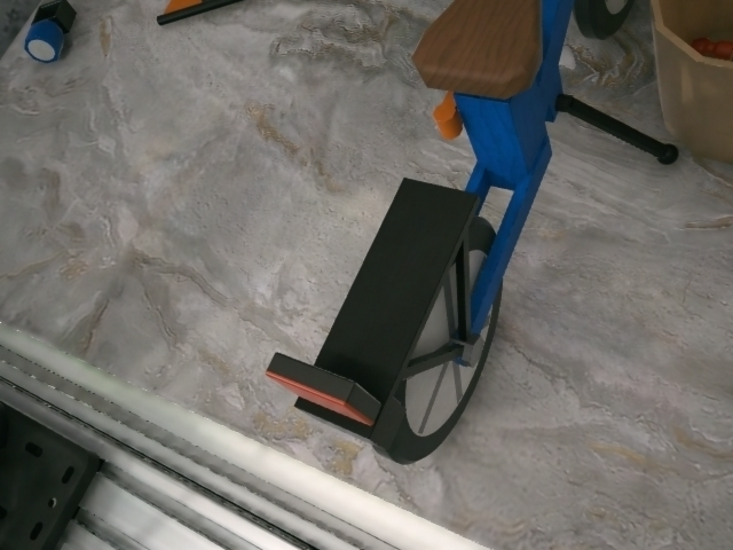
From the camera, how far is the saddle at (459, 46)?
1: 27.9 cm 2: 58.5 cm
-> 1
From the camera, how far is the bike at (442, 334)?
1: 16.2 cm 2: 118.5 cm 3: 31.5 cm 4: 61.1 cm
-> 3
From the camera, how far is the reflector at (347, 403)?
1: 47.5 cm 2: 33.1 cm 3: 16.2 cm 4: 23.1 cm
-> 4
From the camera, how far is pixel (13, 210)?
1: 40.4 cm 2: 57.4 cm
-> 2
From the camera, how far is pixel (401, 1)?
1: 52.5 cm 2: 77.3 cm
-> 1
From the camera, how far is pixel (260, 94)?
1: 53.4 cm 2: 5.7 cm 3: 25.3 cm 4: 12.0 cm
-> 1
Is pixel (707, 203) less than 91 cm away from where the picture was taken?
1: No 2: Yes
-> 2
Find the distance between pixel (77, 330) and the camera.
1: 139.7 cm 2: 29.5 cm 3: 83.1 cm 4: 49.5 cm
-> 4
